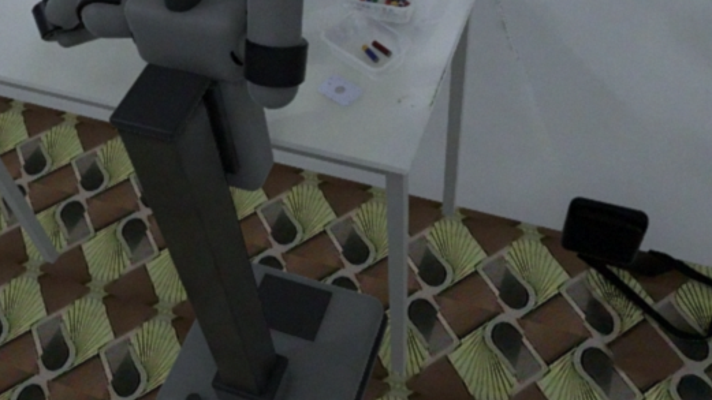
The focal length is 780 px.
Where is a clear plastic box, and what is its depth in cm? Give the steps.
Location: (345, 43)
Endpoints: (333, 23), (400, 64)
Size in pixels = √((400 - 333)² + (64 - 23)²) = 79 px
Physical size ≈ 16.9 cm
Depth = focal length · physical size / size in pixels = 780 · 16.9 / 79 = 166.9 cm
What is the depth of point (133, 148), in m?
1.20
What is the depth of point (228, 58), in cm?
118.4
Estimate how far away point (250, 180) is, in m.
1.41
